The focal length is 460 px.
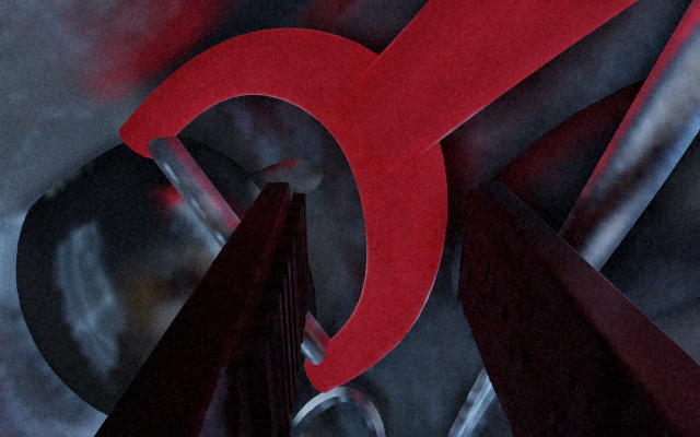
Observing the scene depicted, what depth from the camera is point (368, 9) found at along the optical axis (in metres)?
0.089

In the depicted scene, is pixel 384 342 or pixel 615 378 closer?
pixel 615 378

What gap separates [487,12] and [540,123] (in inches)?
1.22

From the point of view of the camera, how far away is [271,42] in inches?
2.99

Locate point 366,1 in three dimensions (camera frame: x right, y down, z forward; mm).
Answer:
(3, -42, 89)

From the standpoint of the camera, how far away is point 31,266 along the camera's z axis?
4.17 inches

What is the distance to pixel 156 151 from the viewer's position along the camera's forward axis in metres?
0.084

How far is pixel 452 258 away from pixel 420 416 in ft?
0.147

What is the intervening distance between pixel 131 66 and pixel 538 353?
0.235 ft

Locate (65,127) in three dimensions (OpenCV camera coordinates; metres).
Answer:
(-0.050, -0.016, 0.081)

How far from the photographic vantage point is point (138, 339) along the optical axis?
0.099m

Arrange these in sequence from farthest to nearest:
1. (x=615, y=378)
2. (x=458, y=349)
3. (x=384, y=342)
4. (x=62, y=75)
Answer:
(x=458, y=349) → (x=384, y=342) → (x=62, y=75) → (x=615, y=378)

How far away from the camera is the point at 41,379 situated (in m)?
0.114

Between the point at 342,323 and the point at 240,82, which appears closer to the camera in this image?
the point at 240,82

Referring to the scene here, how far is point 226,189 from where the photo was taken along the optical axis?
0.103 meters

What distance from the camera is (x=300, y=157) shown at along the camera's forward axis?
104 mm

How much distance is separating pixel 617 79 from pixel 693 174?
0.066ft
